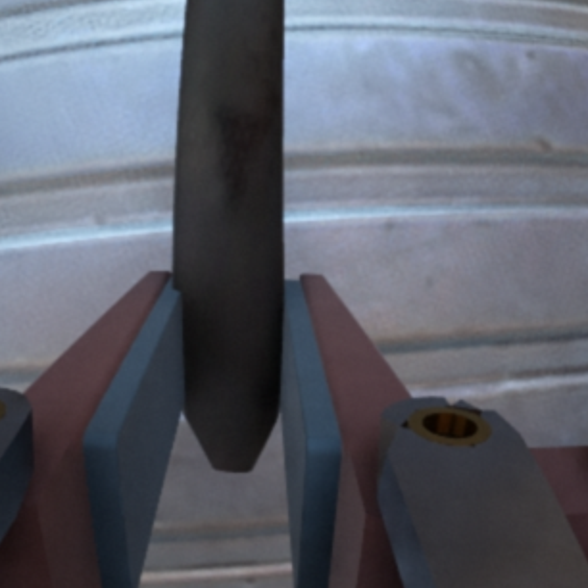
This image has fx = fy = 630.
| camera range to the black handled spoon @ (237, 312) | 9.6 centimetres |
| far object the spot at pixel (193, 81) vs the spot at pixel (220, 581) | The spot at pixel (220, 581) |
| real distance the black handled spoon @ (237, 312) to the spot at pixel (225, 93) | 3.3 centimetres |
